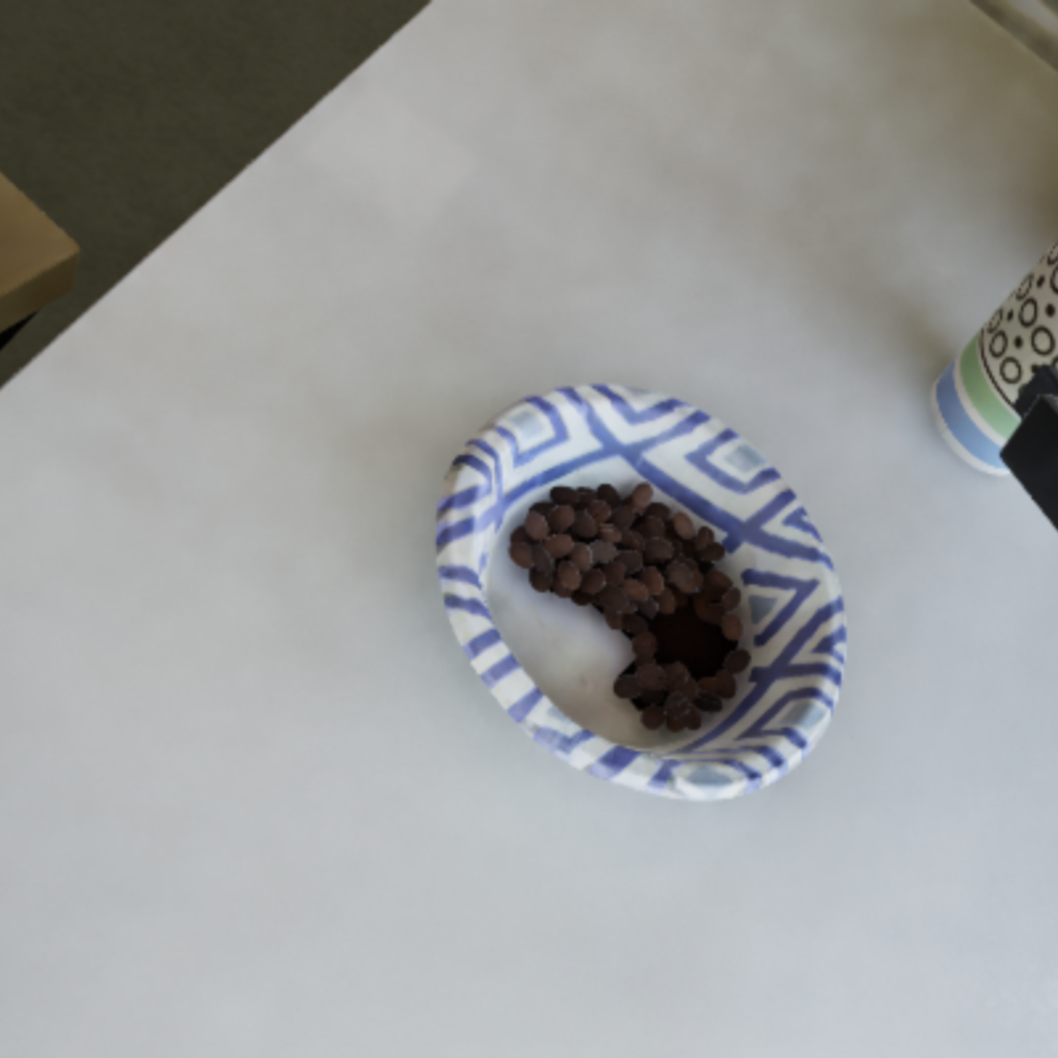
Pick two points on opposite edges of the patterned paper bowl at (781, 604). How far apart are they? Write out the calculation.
Physical size ~ 15.1 cm
Edges: (480, 428), (806, 755)
Apparent size = sqrt((806 - 480)**2 + (755 - 428)**2) = 462 px
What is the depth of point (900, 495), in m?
0.545
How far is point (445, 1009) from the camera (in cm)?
34.9
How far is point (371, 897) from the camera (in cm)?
35.4
